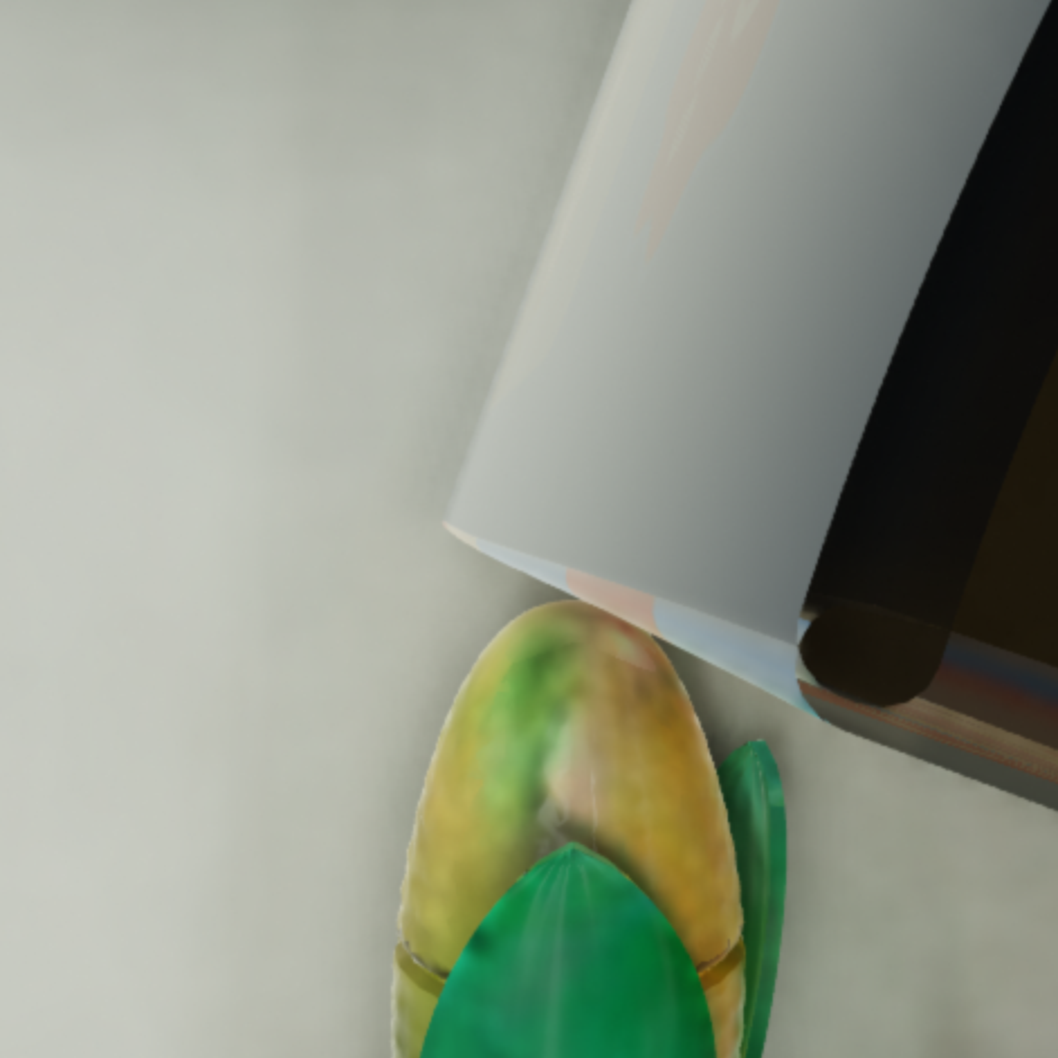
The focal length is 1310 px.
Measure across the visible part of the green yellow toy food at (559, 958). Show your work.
True size: about 4.2 cm
Endpoints: (398, 941), (774, 981)
Size in pixels = sqrt((774 - 398)^2 + (981 - 941)^2) = 378 px
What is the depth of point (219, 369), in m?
0.163
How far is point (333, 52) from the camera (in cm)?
16.7
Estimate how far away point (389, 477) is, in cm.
16.6
